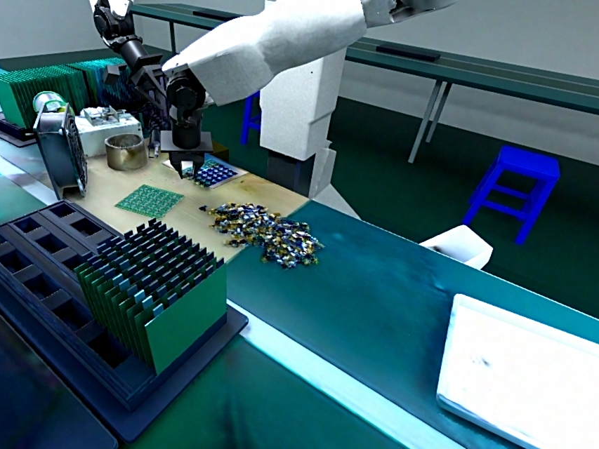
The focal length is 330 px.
the black fume fan near (x=73, y=166) range from camera: 65.3 cm
extra depth of the dark rectangular tray near (x=43, y=285) over the point at (x=78, y=417): 13.7 cm
camera-to-green circuit board panel near (x=163, y=204) distance: 72.4 cm
closer to viewer the brown solder pot near (x=131, y=153) vs the point at (x=359, y=416): the point at (x=359, y=416)
